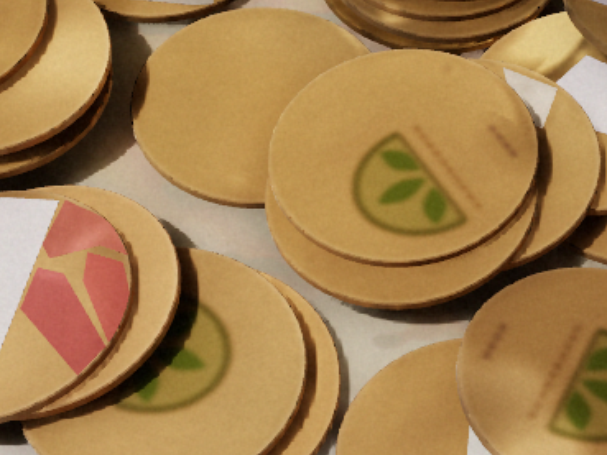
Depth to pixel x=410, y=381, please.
30.7 centimeters

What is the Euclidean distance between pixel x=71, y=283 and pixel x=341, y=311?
5.3 centimeters

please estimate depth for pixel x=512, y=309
31.4 centimeters

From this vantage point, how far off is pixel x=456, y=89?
33.9 centimeters

